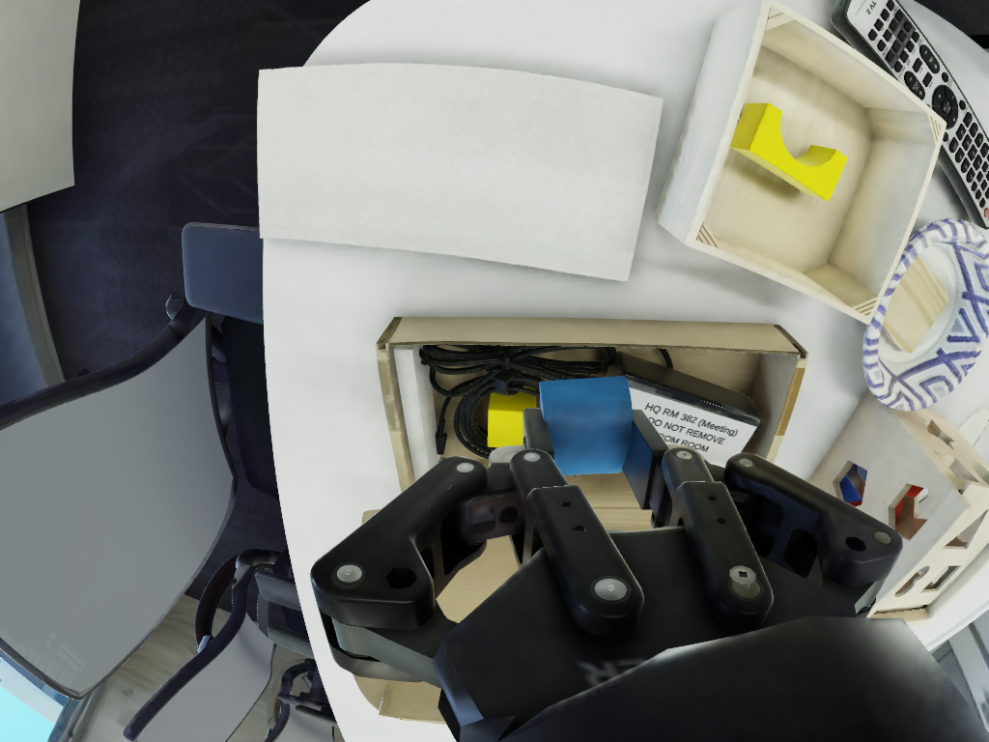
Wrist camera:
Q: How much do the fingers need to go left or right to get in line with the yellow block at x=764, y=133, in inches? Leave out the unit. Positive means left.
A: -4.2
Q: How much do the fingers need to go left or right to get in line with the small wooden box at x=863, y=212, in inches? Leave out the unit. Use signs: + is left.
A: -7.7
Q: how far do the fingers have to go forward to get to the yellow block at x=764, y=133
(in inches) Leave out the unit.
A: 2.4
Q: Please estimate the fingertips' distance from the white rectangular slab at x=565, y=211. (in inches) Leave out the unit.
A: 5.2
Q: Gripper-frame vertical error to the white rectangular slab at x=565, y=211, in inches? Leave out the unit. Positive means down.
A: -3.3
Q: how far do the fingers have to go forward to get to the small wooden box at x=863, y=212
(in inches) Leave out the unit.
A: 3.0
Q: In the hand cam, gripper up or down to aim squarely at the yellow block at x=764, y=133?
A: up
